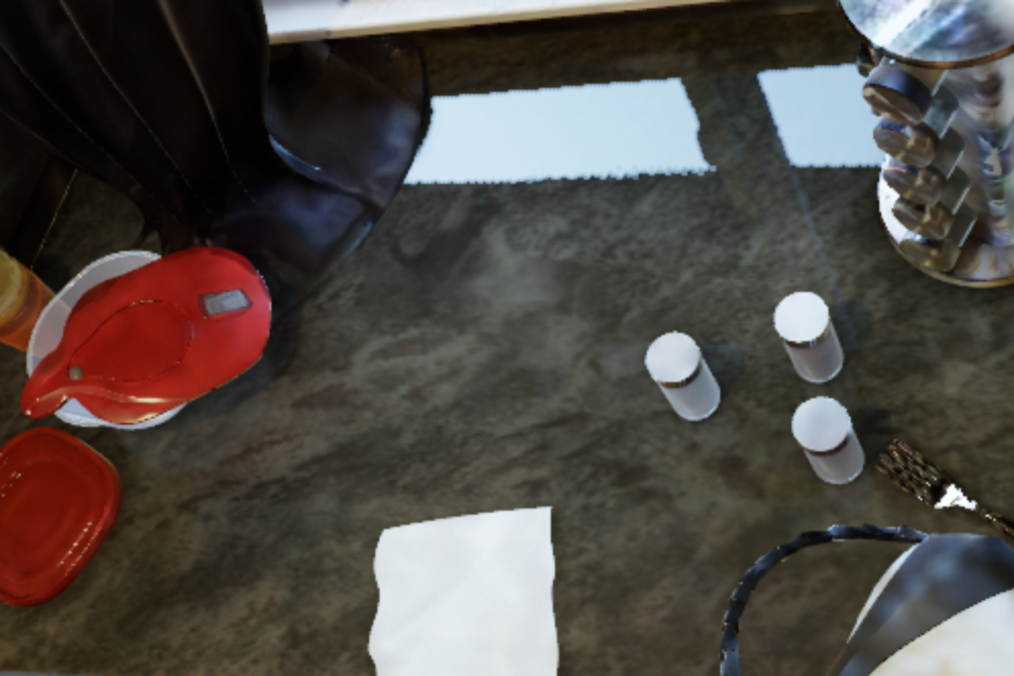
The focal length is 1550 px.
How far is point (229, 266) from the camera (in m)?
1.416
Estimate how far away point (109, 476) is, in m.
1.426
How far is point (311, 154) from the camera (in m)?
1.522
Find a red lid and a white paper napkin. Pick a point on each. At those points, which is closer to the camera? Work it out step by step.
Red lid: at (49, 507), depth ≈ 144.2 cm
White paper napkin: at (466, 623), depth ≈ 128.3 cm
Comparison: 128.3 < 144.2
Closer: white paper napkin
